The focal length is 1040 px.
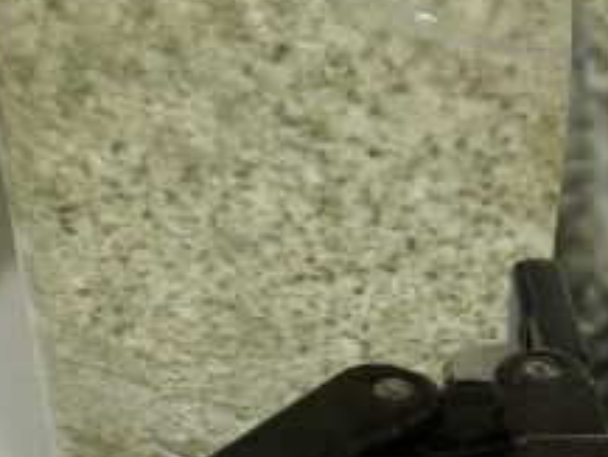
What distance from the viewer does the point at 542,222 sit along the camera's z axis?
1.678 ft

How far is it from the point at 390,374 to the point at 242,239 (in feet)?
1.403

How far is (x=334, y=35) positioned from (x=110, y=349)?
1.000 ft

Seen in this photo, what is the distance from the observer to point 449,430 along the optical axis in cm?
12.1

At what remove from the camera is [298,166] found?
1.628 feet

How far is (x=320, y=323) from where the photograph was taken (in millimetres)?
609

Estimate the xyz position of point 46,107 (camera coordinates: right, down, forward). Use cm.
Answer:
(-11.4, -5.3, 48.1)

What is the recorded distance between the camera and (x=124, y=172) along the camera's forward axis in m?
0.513

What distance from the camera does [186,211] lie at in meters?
0.533

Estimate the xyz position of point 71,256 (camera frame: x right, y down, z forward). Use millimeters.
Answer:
(-124, 15, 576)

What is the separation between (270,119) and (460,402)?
1.158 feet

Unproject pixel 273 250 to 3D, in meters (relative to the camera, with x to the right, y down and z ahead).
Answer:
(-0.016, 0.012, 0.554)

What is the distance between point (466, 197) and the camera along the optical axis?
502 mm

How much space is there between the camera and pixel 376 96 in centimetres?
45.3

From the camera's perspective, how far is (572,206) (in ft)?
0.576

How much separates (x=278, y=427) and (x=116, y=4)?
34.1cm

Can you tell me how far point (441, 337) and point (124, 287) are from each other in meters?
0.184
